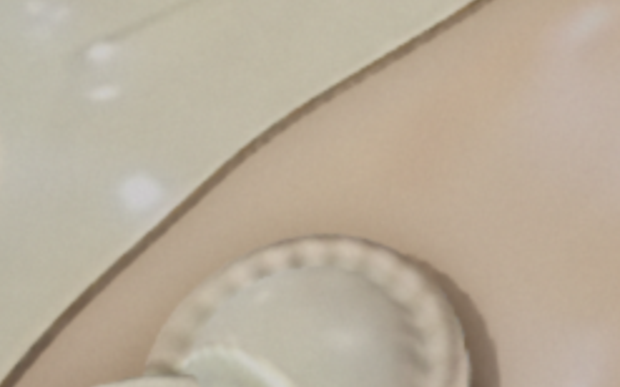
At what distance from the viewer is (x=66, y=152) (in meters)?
0.231

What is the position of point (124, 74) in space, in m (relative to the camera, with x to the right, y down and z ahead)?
(-0.032, -0.021, 0.241)

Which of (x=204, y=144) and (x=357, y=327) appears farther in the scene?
(x=204, y=144)

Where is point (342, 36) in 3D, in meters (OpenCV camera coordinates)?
(0.006, -0.027, 0.237)

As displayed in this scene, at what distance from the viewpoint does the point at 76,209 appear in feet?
0.730

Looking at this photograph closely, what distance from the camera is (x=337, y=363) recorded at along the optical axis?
7.16 inches

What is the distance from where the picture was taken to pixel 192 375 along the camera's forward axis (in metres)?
0.190

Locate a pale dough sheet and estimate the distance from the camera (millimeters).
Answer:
(121, 33), 248 millimeters

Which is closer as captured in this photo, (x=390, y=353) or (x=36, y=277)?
(x=390, y=353)

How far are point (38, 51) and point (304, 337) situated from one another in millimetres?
92

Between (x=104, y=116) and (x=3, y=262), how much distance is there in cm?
3.2

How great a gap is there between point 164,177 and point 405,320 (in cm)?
5.5

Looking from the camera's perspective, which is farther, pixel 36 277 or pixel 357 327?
pixel 36 277

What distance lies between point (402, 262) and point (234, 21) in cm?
6.7

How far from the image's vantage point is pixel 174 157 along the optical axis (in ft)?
0.744

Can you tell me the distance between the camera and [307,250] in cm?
20.4

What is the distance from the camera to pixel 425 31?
23.5 cm

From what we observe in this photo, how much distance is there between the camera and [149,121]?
0.232 m
